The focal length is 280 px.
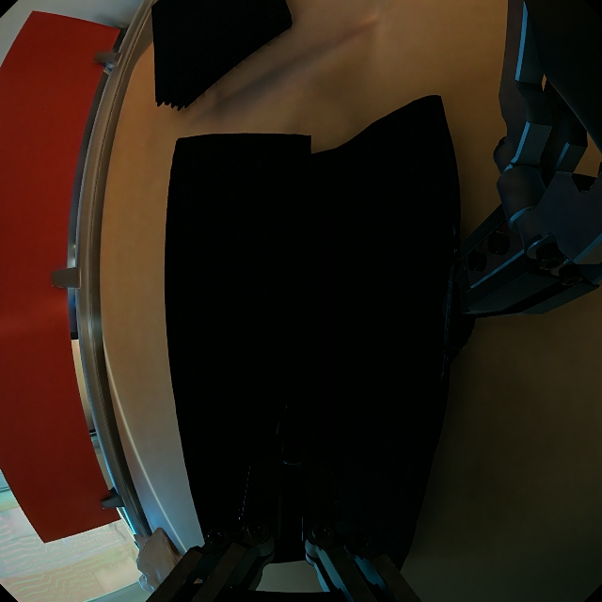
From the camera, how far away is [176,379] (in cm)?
14.4

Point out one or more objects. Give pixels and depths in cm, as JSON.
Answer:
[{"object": "folded black towel", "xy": [276, 15], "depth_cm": 15.6}]

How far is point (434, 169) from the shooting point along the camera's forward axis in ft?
0.329

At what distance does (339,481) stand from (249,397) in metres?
0.091

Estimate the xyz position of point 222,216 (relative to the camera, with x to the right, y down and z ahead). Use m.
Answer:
(-0.040, -0.043, 0.137)

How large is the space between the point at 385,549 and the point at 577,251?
7.26 inches

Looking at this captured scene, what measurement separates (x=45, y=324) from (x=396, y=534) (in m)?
0.751

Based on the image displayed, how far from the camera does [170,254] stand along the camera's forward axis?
13.7cm

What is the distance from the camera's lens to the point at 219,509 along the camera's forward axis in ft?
0.496

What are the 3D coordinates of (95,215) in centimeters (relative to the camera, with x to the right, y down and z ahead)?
(-48.6, -20.1, 53.0)

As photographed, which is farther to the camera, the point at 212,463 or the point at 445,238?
the point at 212,463

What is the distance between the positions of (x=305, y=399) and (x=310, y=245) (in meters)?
0.078

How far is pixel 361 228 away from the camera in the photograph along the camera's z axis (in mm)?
143

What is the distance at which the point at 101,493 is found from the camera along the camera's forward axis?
0.565 metres

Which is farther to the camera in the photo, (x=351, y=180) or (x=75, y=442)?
(x=75, y=442)

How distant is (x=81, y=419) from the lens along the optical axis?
54.7 centimetres

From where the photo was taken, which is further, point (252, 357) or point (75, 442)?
point (75, 442)

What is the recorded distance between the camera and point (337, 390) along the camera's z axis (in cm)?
16.3
